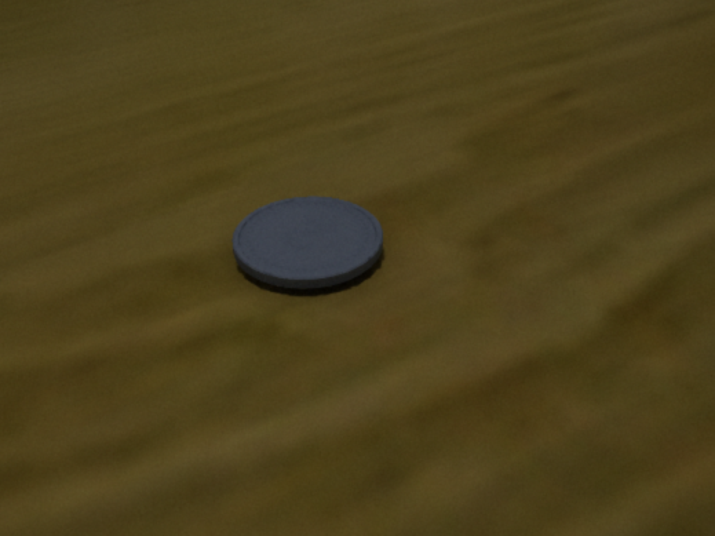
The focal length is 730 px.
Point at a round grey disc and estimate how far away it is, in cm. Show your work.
Position in the image: (335, 240)
Edges: (232, 249), (382, 235)
Span in pixels = sqrt((382 - 232)^2 + (249 - 235)^2) = 151 px
Physical span: about 1.9 cm
Distance from the camera = focal length * physical span / span in pixels = 730 * 1.9 / 151 = 9.2 cm
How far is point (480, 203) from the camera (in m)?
0.103
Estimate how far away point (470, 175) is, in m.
0.110
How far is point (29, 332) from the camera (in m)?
0.087
